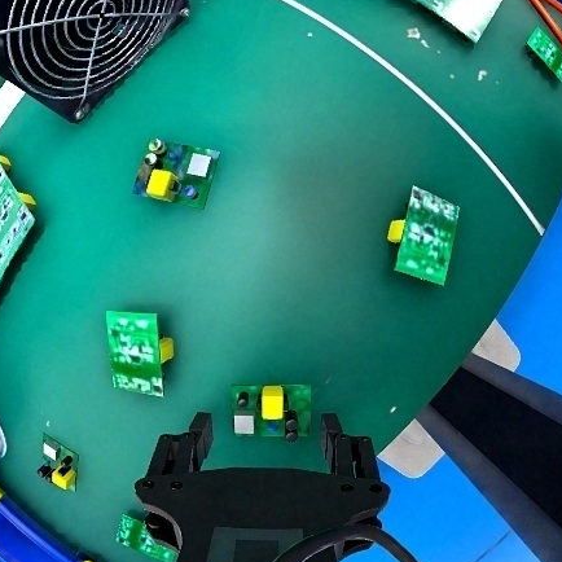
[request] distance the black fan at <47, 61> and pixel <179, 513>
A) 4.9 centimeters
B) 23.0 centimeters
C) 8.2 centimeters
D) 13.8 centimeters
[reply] B) 23.0 centimeters
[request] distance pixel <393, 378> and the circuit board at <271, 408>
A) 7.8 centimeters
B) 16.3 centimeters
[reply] A) 7.8 centimeters
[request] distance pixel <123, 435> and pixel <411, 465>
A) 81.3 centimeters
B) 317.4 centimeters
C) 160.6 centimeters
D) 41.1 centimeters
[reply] A) 81.3 centimeters
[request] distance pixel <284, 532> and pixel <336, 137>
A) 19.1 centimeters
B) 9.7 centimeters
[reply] A) 19.1 centimeters
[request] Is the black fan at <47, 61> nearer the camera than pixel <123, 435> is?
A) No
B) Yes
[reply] B) Yes
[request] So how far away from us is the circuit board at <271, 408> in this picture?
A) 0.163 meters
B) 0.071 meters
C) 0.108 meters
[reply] A) 0.163 meters
